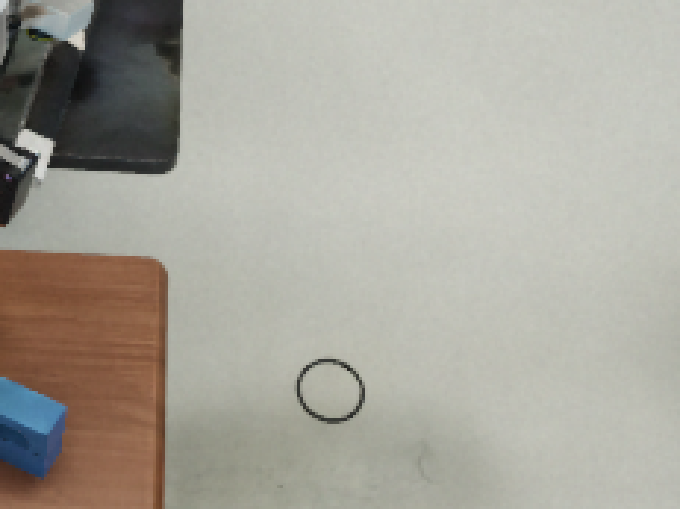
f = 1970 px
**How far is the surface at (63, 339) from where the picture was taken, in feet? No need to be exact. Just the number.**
5

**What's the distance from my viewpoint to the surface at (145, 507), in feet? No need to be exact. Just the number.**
5

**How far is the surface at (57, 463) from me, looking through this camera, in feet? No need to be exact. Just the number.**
5

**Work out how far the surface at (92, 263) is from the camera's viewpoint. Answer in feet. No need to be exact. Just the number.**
5

